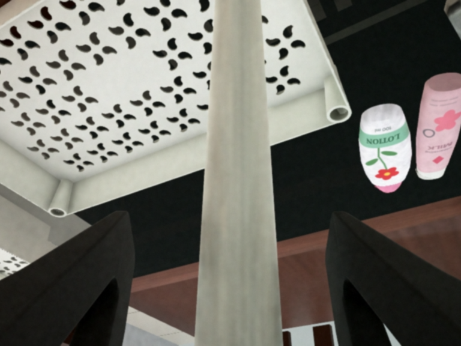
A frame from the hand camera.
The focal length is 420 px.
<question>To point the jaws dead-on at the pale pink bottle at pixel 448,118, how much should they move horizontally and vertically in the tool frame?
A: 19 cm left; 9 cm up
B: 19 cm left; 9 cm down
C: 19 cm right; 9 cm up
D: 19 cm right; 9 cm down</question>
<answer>D: 19 cm right; 9 cm down</answer>
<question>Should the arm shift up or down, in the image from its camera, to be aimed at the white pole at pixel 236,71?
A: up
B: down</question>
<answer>A: up</answer>
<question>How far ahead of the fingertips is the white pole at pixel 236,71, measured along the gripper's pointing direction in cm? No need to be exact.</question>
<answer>4 cm</answer>
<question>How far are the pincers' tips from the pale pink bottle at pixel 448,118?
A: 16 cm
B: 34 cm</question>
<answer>B: 34 cm</answer>
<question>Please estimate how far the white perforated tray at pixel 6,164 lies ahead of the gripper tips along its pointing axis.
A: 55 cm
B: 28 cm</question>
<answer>B: 28 cm</answer>
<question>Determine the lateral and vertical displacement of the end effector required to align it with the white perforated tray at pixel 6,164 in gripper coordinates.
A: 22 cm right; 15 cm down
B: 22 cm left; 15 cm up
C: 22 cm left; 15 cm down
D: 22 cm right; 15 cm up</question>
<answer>C: 22 cm left; 15 cm down</answer>
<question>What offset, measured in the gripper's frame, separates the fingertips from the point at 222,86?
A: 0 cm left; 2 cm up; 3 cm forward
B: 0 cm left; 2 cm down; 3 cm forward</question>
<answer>A: 0 cm left; 2 cm up; 3 cm forward</answer>
